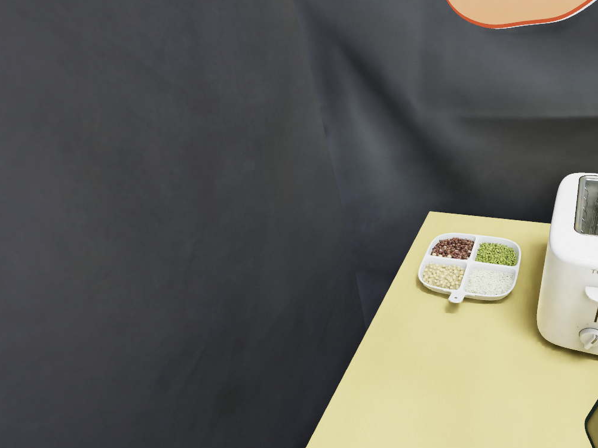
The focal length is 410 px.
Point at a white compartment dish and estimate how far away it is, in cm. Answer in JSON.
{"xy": [439, 269], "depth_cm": 73.1}
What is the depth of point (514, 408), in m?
0.517
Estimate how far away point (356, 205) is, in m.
1.110
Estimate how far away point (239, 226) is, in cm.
69.2
